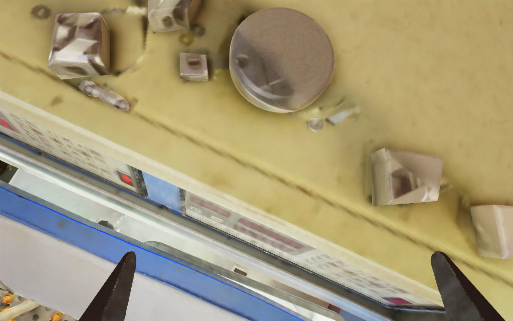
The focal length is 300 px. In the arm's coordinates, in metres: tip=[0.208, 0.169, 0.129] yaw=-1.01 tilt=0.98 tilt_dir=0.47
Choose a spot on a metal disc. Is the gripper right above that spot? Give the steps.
Metal disc: at (285, 50)
Where the gripper would land: (241, 221)
Offset right in the image: about 0.019 m
Offset up in the image: about 0.111 m
Image right, in the arm's axes = (cos(yaw), sin(yaw)) = (cos(-1.01), sin(-1.01)) = (0.532, -0.847)
Image up, in the arm's axes = (-sin(yaw), cos(yaw)) = (0.847, 0.532)
Move = offset right * image right + offset up * image up = 0.019 * (0.532, -0.847) + 0.111 * (0.847, 0.532) = (0.104, 0.043) m
Goal = tip + move = (0.208, 0.169) + (0.104, 0.043) = (0.312, 0.212) m
Length of the move = sqrt(0.104^2 + 0.043^2) = 0.113 m
Lined up (within 0.02 m)? 0.113 >= 0.02, so no
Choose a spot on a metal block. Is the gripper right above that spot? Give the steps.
Metal block: at (67, 57)
Where the gripper would land: (241, 221)
Offset right in the image: about -0.114 m
Offset up in the image: about 0.097 m
Image right, in the arm's axes = (cos(yaw), sin(yaw)) = (cos(-1.01), sin(-1.01)) = (0.532, -0.847)
Image up, in the arm's axes = (-sin(yaw), cos(yaw)) = (0.847, 0.532)
Move = offset right * image right + offset up * image up = -0.114 * (0.532, -0.847) + 0.097 * (0.847, 0.532) = (0.022, 0.148) m
Goal = tip + move = (0.208, 0.169) + (0.022, 0.148) = (0.230, 0.317) m
Length of the move = sqrt(0.022^2 + 0.148^2) = 0.150 m
Lined up (within 0.02 m)? 0.150 >= 0.02, so no
